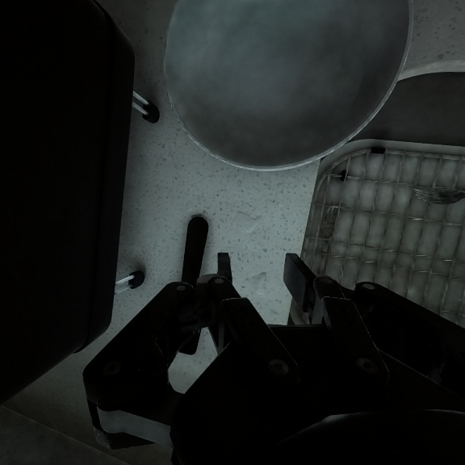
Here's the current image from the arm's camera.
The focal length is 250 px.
### Work out whether, in its camera frame, the gripper shifts up or down to point straight at the black dish drying rack @ [124, 55].
Up.

### Operator question: is the fork @ [442, 198] to the gripper's left in this view? Reply YES or NO.
NO.

### If the end effector should aim straight at the metal sink grid @ [343, 175], what in-plane move is needed?
Right 204mm, up 35mm.

### What left-right shift would put the TCP in line with the black scoop @ [200, 225]?
Left 41mm.

### Need to know: does aligning with the black dish drying rack @ [124, 55] require a leftward move of the jaws? Reply YES or NO.
YES.

### Would you say the surface at [93, 190] is less than 400mm from the gripper's fingertips? Reply YES or NO.
YES.

### Are the jaws nearer the surface at [461, 7] or the surface at [363, 87]?
The surface at [363, 87].

